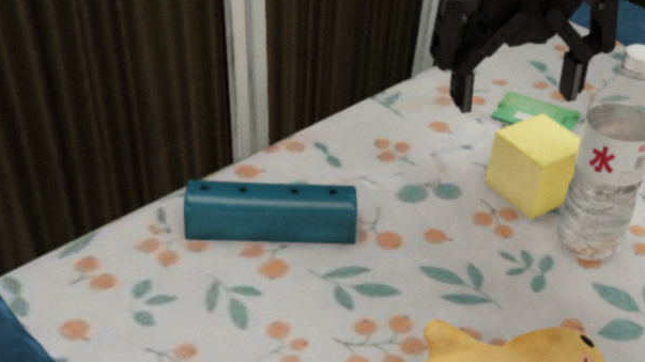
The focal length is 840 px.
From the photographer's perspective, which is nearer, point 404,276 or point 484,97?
point 404,276

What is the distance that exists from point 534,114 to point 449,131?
0.379 ft

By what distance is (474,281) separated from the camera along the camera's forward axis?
796mm

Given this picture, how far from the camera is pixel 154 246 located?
0.812 m

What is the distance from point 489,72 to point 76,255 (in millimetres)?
591

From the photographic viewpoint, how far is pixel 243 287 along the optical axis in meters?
0.774

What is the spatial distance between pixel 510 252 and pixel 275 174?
26.2 cm

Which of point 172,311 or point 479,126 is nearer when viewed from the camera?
point 172,311

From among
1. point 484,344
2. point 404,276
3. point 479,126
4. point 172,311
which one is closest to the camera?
point 484,344

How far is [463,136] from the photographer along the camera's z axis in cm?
99.0

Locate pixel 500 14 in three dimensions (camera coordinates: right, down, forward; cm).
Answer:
(13.6, -12.8, 64.5)

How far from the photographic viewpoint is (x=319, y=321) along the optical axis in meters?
0.745

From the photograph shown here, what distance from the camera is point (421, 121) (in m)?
1.011

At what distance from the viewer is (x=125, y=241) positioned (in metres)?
0.816

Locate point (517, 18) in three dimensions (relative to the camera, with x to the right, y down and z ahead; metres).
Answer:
(0.148, -0.124, 0.640)

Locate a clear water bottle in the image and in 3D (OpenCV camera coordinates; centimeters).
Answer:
(602, 197), at (25.8, 1.5, 77.3)

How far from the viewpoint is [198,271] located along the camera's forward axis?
2.586 ft

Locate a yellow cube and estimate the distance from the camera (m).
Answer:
(531, 181), 0.853 m

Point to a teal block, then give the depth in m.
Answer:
[250,206], 0.811 m

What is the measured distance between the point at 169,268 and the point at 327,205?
0.527 ft
